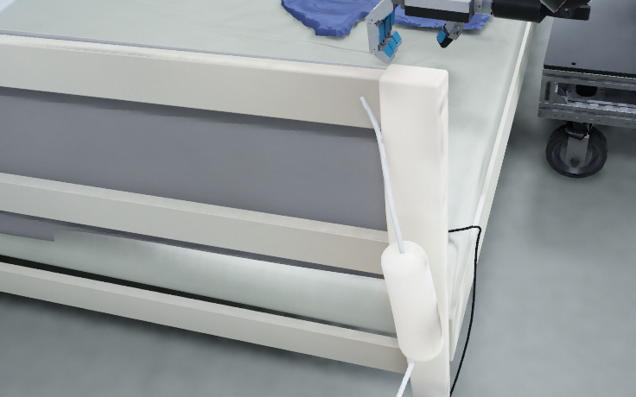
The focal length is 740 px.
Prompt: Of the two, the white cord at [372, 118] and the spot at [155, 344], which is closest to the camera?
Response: the white cord at [372, 118]

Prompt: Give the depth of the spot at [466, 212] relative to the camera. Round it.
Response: approx. 1.1 m

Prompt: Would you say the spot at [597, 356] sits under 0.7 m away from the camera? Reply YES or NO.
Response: NO

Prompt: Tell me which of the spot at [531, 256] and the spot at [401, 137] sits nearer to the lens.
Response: the spot at [401, 137]

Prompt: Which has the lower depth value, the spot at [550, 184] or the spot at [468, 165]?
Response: the spot at [468, 165]

